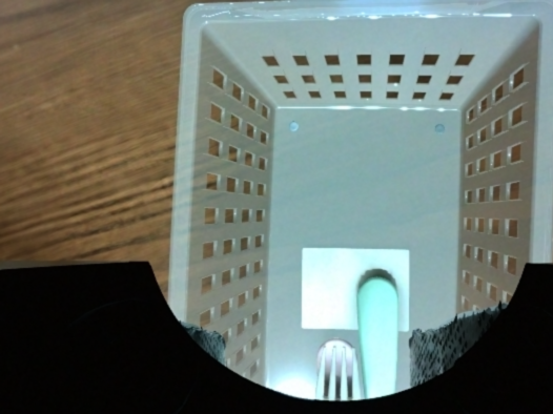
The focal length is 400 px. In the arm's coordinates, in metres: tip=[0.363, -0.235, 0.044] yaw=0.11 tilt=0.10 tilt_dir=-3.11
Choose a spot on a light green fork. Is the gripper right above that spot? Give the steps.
Light green fork: pixel (371, 315)
Spot straight below the gripper: (352, 277)
Error right in the picture ≈ 0.010 m
Error up in the picture ≈ -0.019 m
Picture right, in the arm's axes = (cos(yaw), sin(yaw)) = (cos(0.11), sin(0.11)) = (0.994, 0.110)
Picture up, in the arm's axes = (-sin(yaw), cos(yaw)) = (-0.110, 0.994)
Move = error right · picture right + error up · picture up = 0.010 · (0.994, 0.110) + (-0.019) · (-0.110, 0.994) = (0.012, -0.018) m
Target = tip + move = (0.363, -0.235) + (0.012, -0.018) = (0.375, -0.253) m
Length of the move = √(0.012² + (-0.018)²) = 0.022 m
Lined up (within 0.02 m)? 0.022 ≥ 0.02, so no
